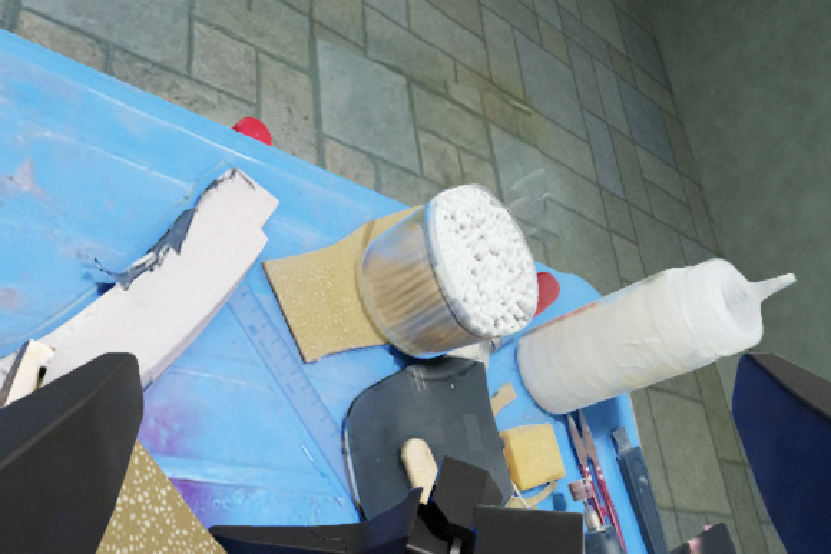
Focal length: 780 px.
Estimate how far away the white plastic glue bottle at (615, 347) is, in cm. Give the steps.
Actual span ≈ 6.6 cm
Edge pixels: (598, 299), (630, 391)
Apparent span = √((630 − 598)² + (391 − 299)²) = 97 px
Distance = focal length × actual span / apparent span = 780 × 6.6 / 97 = 53.1 cm
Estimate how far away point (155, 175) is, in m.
0.41
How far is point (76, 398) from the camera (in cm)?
9.3
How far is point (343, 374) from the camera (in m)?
0.45
